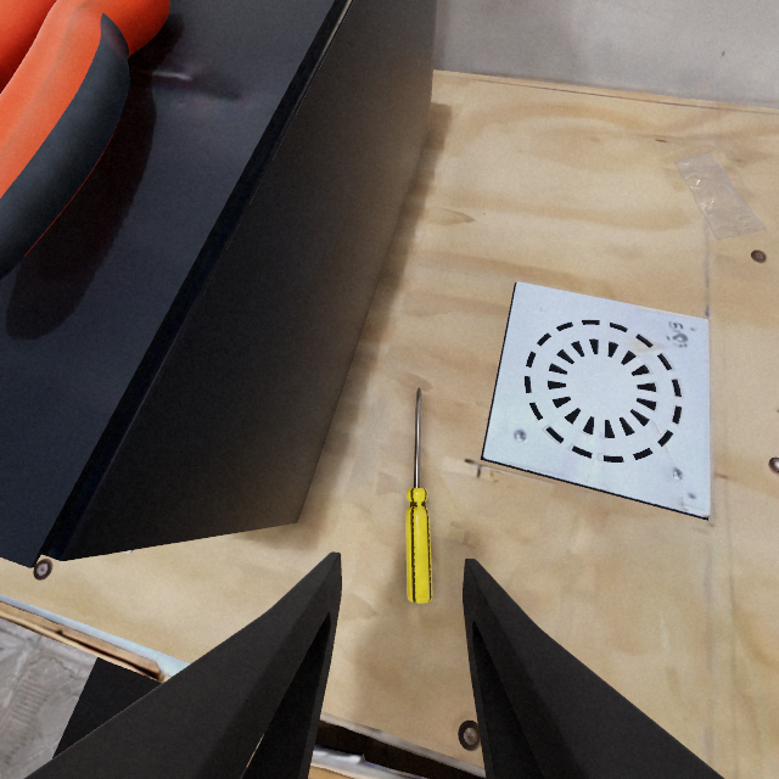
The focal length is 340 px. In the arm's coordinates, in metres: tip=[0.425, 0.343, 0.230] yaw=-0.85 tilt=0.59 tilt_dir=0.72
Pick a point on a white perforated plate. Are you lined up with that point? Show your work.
White perforated plate: pixel (614, 405)
Where the gripper would land: (404, 534)
Gap right in the picture: about 0.155 m
Gap up in the picture: about 0.094 m
Picture right, in the arm's axes = (cos(yaw), sin(yaw)) = (cos(-0.85), sin(-0.85)) = (0.660, -0.751)
Picture up, in the arm's axes = (-sin(yaw), cos(yaw)) = (0.751, 0.660)
Move = gap right * picture right + gap up * picture up = 0.155 * (0.660, -0.751) + 0.094 * (0.751, 0.660) = (0.173, -0.054) m
Goal = tip + move = (0.425, 0.343) + (0.173, -0.054) = (0.598, 0.289) m
Distance to move = sqrt(0.173^2 + (-0.054)^2) = 0.181 m
Lined up (within 0.02 m)? 0.181 >= 0.02, so no
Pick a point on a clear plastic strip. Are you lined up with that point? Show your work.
Clear plastic strip: pixel (711, 185)
Where the gripper would land: (404, 534)
Gap right in the picture: about 0.274 m
Gap up in the picture: about 0.304 m
Picture right, in the arm's axes = (cos(yaw), sin(yaw)) = (cos(-0.85), sin(-0.85)) = (0.660, -0.751)
Picture up, in the arm's axes = (-sin(yaw), cos(yaw)) = (0.751, 0.660)
Move = gap right * picture right + gap up * picture up = 0.274 * (0.660, -0.751) + 0.304 * (0.751, 0.660) = (0.409, -0.005) m
Goal = tip + move = (0.425, 0.343) + (0.409, -0.005) = (0.834, 0.338) m
Distance to move = sqrt(0.409^2 + (-0.005)^2) = 0.409 m
Lined up (within 0.02 m)? 0.409 >= 0.02, so no
